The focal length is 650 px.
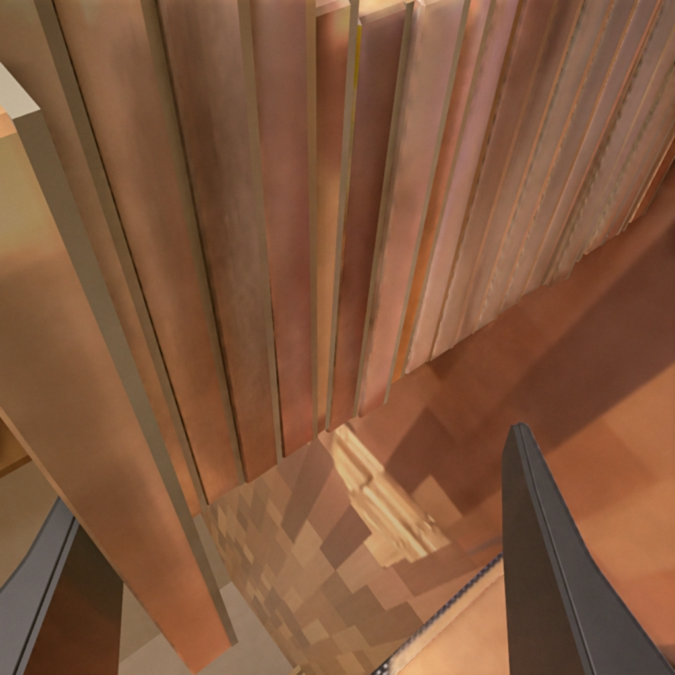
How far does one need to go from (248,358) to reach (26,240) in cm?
10.7

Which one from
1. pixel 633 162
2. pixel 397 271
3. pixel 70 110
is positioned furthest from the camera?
pixel 633 162

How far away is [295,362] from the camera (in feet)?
0.569

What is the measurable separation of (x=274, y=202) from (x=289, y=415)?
0.263 ft

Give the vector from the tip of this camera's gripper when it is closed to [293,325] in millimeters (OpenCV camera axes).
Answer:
(-6, -23, 34)

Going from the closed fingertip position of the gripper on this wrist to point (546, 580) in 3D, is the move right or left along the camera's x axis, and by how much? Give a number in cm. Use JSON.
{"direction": "right", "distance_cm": 3.8}

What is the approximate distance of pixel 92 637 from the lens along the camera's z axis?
0.115m

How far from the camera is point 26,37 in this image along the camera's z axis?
0.078 m

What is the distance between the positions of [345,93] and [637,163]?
0.655 feet

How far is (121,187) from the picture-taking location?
0.103 m

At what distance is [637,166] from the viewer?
0.284m

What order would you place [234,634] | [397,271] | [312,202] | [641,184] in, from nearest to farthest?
[312,202], [234,634], [397,271], [641,184]

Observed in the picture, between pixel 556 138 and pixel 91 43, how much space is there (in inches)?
6.42

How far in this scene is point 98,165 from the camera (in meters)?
0.096

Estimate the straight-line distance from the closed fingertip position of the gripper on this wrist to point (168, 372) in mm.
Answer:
38

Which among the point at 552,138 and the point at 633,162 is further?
the point at 633,162

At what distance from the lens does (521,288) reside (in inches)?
11.04

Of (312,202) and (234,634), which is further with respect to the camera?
(234,634)

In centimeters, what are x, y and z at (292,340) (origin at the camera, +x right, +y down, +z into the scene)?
(-1.1, 0.1, 16.5)

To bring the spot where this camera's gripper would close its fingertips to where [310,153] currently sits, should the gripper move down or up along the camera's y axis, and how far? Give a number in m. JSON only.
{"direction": "up", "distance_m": 0.055}

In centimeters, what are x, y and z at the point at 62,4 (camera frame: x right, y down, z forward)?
(-3.3, -4.1, 8.0)

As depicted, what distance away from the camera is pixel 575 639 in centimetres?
9.5

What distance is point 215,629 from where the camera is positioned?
152 mm

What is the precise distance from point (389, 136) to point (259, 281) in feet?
0.146

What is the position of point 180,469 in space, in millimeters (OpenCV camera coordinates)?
(-41, 35, 173)

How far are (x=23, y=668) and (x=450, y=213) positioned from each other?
0.156 meters

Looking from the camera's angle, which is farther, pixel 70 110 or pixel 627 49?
pixel 627 49
